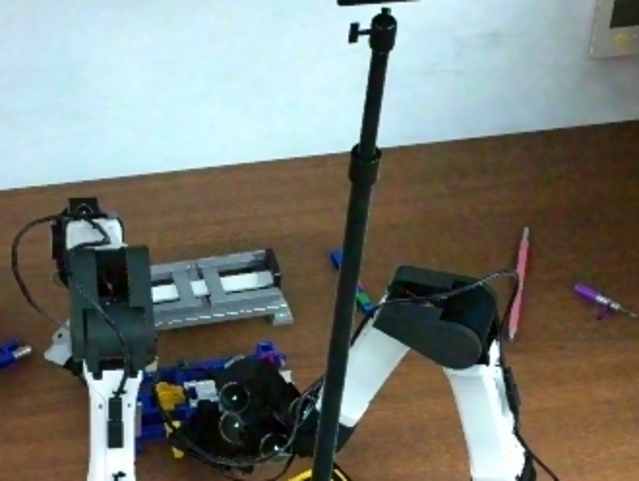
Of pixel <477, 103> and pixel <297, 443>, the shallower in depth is pixel <297, 443>.
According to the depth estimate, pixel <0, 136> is 4.08 m from the camera.
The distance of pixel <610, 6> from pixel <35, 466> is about 1.04 m.
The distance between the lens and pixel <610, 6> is 4.17 m.
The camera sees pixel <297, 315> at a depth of 4.01 m.
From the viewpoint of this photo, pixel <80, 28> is 3.98 m away.
